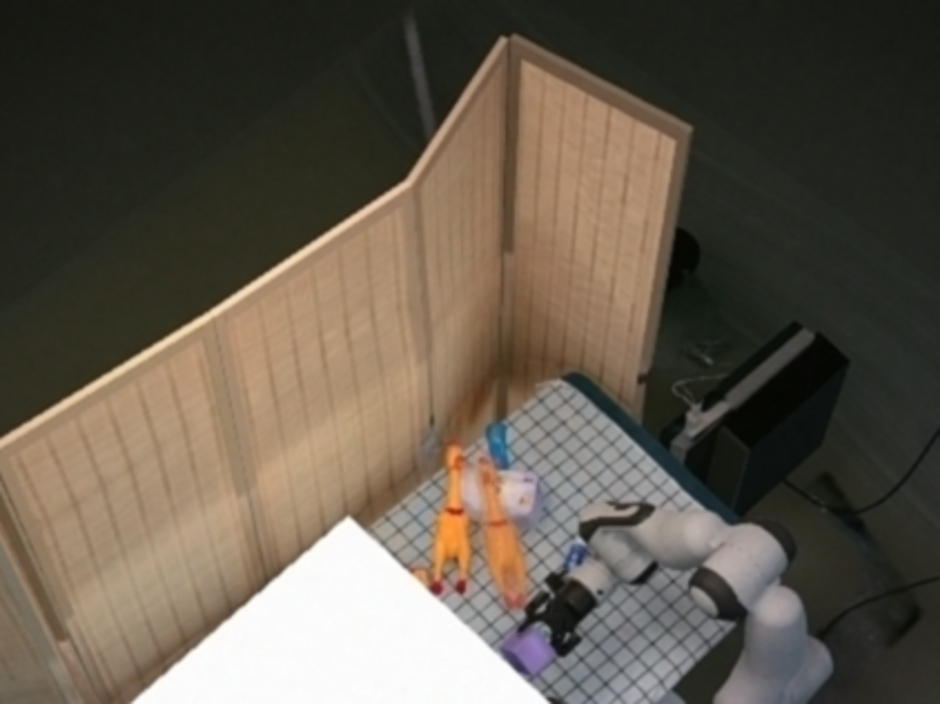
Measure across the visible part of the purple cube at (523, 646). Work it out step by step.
Physical size ~ 9.4 cm
Edge pixels: (510, 633), (543, 666)
Size in the image = sqrt((543 - 510)**2 + (666 - 633)**2) = 47 px
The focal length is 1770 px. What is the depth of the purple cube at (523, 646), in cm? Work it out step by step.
Distance = focal length * physical size / size in the image = 1770 * 9.4 / 47 = 354.0 cm
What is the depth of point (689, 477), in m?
4.04
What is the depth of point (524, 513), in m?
3.92
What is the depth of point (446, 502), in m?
4.04
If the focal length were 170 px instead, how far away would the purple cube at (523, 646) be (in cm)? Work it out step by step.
Distance = focal length * physical size / size in the image = 170 * 9.4 / 47 = 34.0 cm
